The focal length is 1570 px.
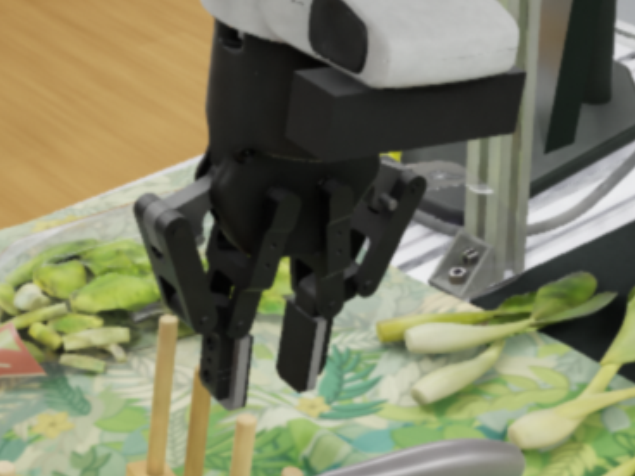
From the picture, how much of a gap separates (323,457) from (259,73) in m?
0.30

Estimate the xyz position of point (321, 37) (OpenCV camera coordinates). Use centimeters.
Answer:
(0.2, -7.1, 55.6)

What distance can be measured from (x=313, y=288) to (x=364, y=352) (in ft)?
0.83

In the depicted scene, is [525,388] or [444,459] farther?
[525,388]

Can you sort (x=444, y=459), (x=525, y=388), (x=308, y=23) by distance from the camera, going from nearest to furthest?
(x=308, y=23) < (x=444, y=459) < (x=525, y=388)

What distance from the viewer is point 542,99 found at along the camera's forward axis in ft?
3.40

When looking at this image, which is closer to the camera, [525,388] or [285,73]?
[285,73]

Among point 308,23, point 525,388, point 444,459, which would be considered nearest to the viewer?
point 308,23

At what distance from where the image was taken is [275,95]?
0.59m

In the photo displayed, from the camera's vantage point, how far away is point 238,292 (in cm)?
64.1

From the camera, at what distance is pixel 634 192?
3.559 ft

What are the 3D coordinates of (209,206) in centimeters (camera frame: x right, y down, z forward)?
(-4.3, -1.3, 62.1)

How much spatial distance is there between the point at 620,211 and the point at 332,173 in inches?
19.04

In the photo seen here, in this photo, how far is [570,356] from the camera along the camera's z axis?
912mm

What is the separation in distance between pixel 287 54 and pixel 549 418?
1.097ft

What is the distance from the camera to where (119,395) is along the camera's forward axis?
895 millimetres

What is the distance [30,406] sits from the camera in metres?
0.89

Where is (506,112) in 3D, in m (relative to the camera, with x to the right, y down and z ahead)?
(0.071, -0.047, 0.590)

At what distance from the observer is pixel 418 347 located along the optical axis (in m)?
0.91

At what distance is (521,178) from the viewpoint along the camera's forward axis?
96.1cm

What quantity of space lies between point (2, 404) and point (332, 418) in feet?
0.62

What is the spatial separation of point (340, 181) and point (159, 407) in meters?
0.20
